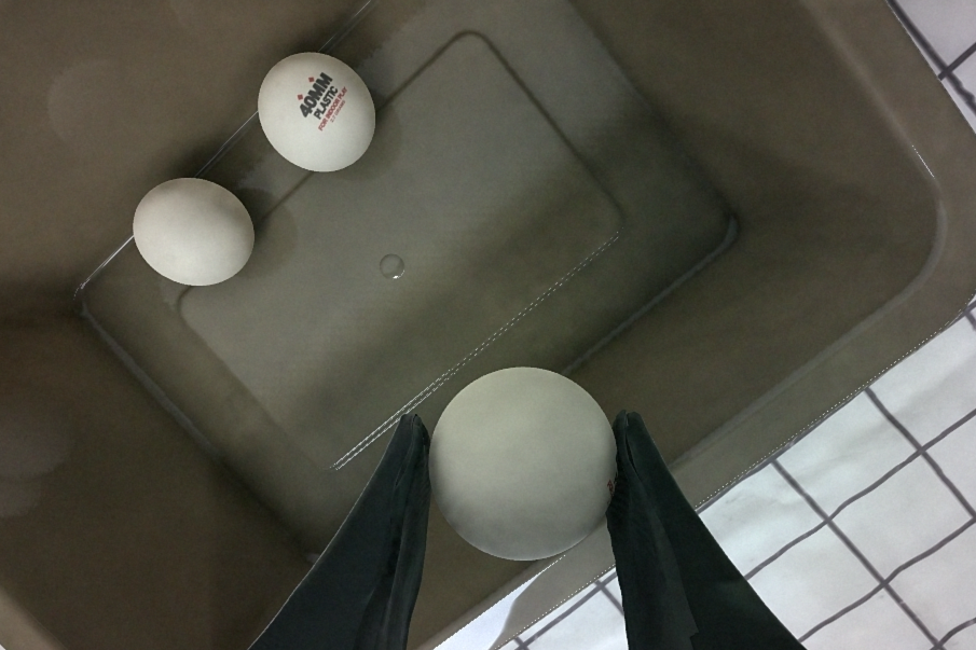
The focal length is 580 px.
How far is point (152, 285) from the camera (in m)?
0.248
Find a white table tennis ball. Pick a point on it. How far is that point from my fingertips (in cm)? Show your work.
Where the fingertips would meet: at (523, 435), depth ≈ 13.1 cm
White table tennis ball: at (537, 440), depth ≈ 10.6 cm
Forward = object depth - fingertip depth = 10.6 - 13.1 = -2.5 cm
Right of the fingertips ≈ 0.2 cm
Down from the fingertips ≈ -0.3 cm
Straight-line distance = √(forward² + right² + down²) = √((-2.5)² + 0.2² + (-0.3)²) = 2.5 cm
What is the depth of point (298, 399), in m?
0.252
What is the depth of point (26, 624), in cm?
17.8
